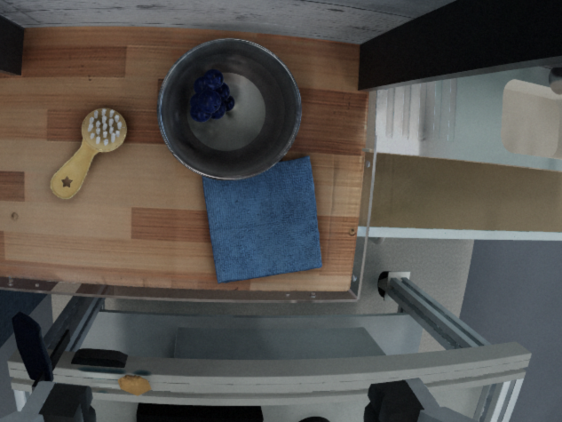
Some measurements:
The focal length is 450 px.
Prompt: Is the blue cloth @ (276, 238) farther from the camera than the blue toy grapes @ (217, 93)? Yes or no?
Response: yes

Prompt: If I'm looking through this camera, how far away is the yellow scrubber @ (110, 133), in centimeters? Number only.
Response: 37

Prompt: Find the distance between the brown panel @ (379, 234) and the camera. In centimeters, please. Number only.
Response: 53

